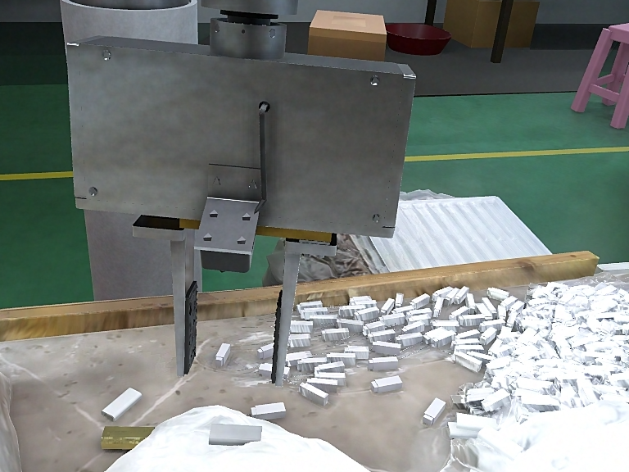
> From the camera's point of view, is the loose white block at (327, 388) more than 90 cm away? Reply YES or NO.
NO.
> farther from camera: the white rectangular block at (225, 437) than the spot at pixel (82, 290)? Reply YES or NO.
NO.
> Which of the spot at pixel (440, 317) and the spot at pixel (218, 256) is the camera farther from?
spot at pixel (440, 317)
> Please tell me the depth of the spot at pixel (272, 58) as seen from the camera. (in cm) Leave out the unit.
31.1
> How big is the depth gap between the spot at pixel (65, 211) and the spot at pixel (479, 318), in cm? Leave out the unit.
147.0
> What's the camera depth reading for the spot at pixel (302, 89), in cm? Leave out the unit.
30.7
> How far off is the loose white block at (327, 388) from the white rectangular block at (225, 437), in cm? Leave out the unit.
17.4
